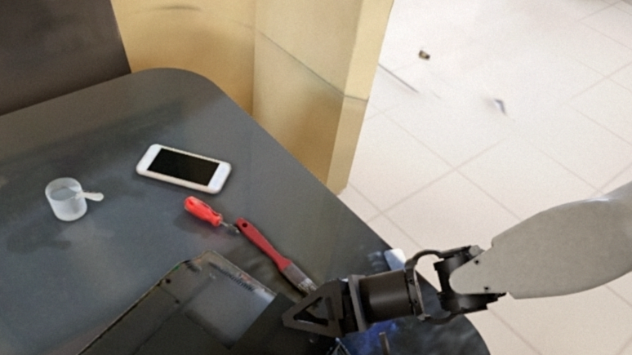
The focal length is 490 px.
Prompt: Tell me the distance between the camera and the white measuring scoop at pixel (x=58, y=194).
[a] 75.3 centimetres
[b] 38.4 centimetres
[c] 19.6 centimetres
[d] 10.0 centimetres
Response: a

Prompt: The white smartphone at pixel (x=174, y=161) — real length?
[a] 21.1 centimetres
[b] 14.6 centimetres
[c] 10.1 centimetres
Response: b

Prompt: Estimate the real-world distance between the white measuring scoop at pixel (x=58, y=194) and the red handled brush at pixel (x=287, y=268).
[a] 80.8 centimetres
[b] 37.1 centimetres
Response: b

